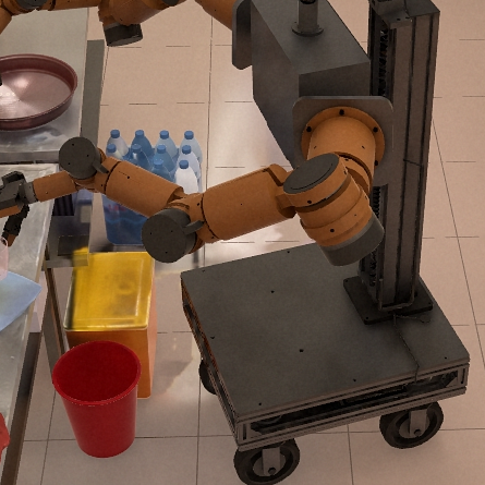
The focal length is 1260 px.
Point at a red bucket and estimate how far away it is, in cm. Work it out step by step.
Pixel: (99, 423)
Endpoints: (88, 455), (100, 341)
Size in pixels = sqrt((100 - 88)^2 + (455 - 341)^2) = 115 px
Physical size ≈ 30.7 cm
Depth = focal length * physical size / size in pixels = 1260 * 30.7 / 115 = 336.4 cm
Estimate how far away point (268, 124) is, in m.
2.858
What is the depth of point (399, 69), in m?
2.732
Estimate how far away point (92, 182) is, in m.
2.548
